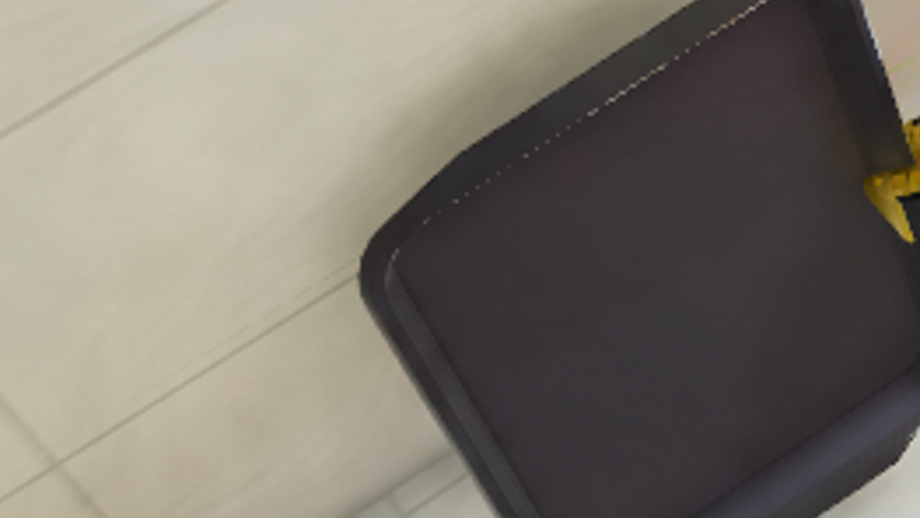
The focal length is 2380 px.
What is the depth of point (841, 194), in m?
1.348
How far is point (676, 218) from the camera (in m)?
1.298
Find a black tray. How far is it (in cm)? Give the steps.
Position in the image: (785, 355)
Edge pixels: (454, 456), (915, 157)
Size in pixels = √((915 - 454)² + (456 - 157)²) = 549 px
Physical size ≈ 30.5 cm
Depth = focal length × physical size / size in pixels = 2380 × 30.5 / 549 = 132.2 cm
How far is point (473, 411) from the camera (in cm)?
130.2
